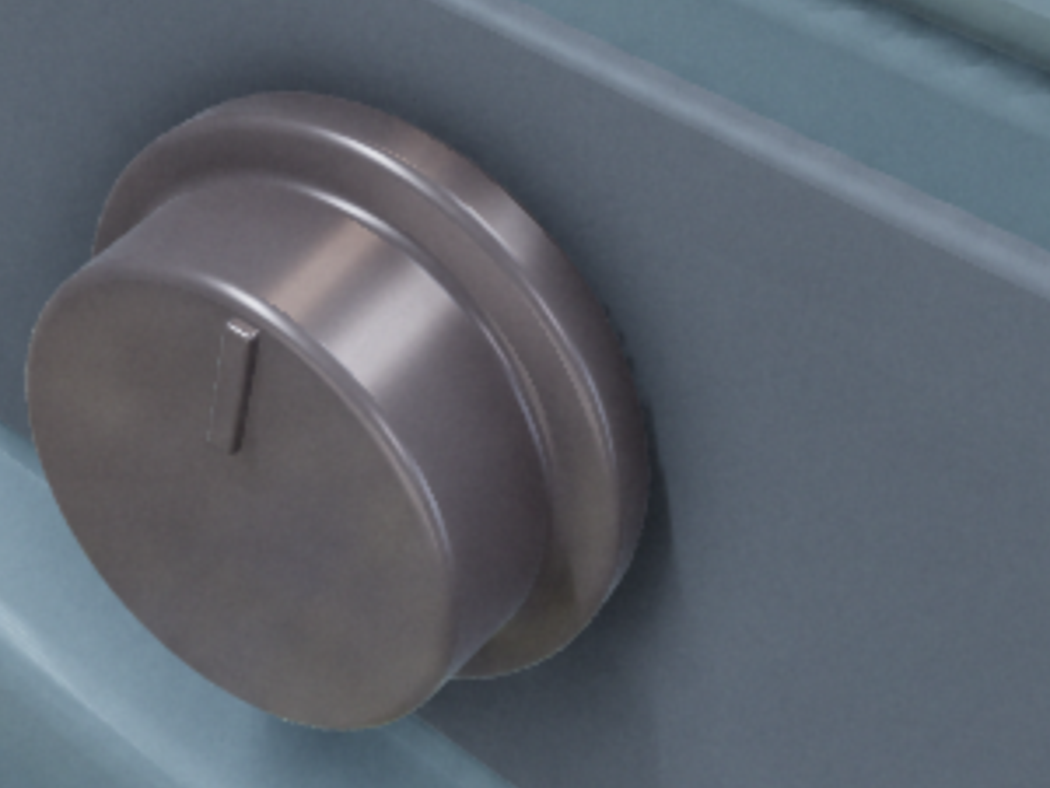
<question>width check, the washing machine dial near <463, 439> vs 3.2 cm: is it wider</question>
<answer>yep</answer>
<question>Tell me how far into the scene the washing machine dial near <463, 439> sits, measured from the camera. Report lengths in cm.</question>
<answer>approximately 9.2 cm</answer>
